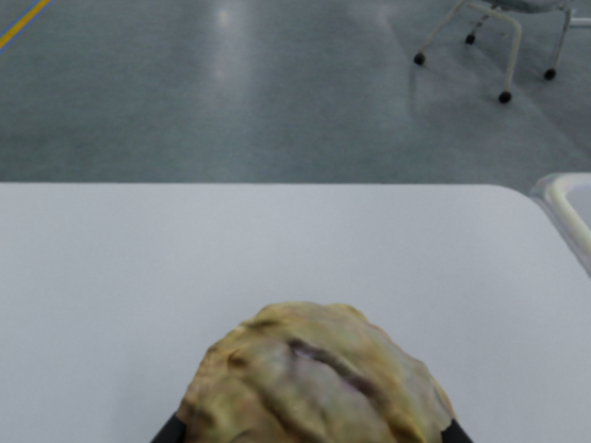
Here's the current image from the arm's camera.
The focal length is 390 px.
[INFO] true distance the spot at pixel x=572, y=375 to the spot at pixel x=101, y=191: 315 millimetres.
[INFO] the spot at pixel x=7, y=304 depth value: 224 millimetres.
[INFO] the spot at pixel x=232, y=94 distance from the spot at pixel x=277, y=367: 1808 millimetres.
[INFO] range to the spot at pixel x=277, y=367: 87 millimetres.
